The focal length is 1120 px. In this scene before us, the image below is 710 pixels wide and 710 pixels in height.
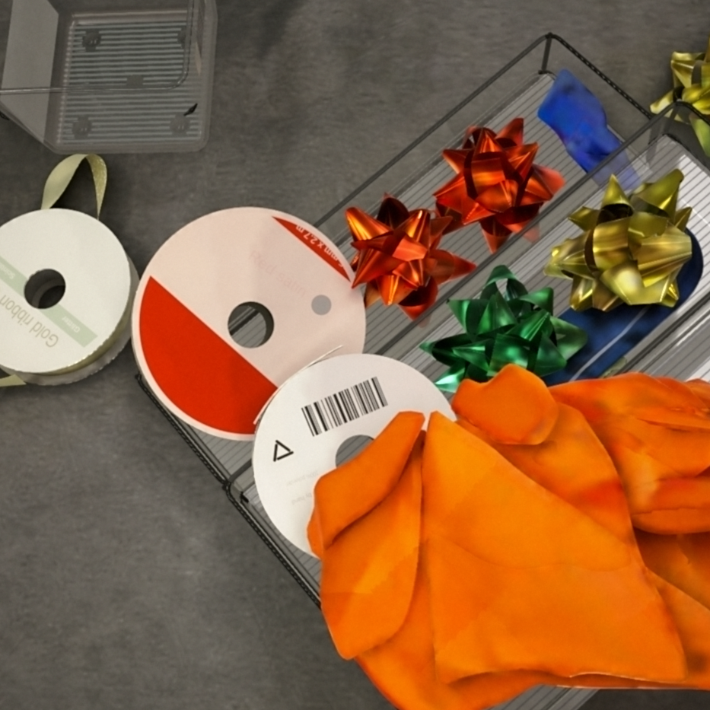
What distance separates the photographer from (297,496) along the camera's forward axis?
16.78 inches

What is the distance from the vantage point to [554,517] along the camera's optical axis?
33.7 cm

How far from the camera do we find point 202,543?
19.90 inches

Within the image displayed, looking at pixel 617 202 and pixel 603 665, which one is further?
pixel 617 202

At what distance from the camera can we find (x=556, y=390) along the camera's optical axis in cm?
36.1

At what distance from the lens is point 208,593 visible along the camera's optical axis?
0.498 m

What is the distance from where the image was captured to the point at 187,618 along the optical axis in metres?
0.496

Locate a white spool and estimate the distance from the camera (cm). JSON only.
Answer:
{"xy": [35, 259], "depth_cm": 53.7}

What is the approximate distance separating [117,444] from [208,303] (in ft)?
0.309

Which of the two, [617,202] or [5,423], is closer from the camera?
[617,202]

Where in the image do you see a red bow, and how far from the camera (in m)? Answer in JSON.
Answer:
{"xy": [387, 243], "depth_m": 0.503}

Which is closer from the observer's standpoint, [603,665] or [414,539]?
[603,665]

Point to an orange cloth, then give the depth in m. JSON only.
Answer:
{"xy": [432, 576], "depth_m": 0.357}

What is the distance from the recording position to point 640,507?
34.5 cm

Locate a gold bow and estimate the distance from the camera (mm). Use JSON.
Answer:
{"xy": [639, 253], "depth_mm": 438}

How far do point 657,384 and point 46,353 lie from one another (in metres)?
0.288

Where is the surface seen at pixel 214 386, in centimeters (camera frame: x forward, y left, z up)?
(47.8, 6.0, -1.3)

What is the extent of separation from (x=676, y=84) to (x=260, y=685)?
0.345 meters

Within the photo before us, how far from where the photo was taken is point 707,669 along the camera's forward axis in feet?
1.122

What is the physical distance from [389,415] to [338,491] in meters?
0.074

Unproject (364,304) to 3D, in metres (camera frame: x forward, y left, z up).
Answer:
(0.493, -0.004, 0.022)

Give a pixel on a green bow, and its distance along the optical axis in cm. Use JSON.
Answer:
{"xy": [466, 355], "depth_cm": 45.1}
